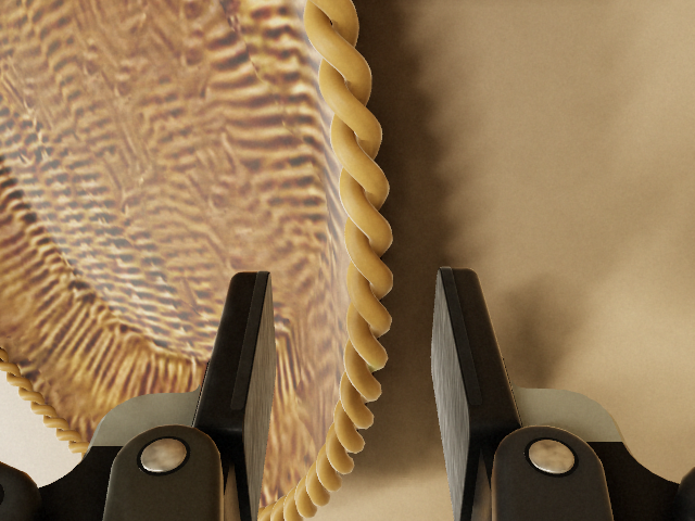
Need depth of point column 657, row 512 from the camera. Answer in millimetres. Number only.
78
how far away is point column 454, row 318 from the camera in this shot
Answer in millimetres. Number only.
103
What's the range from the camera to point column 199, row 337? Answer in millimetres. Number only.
245
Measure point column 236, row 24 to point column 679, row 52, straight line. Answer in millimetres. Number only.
99
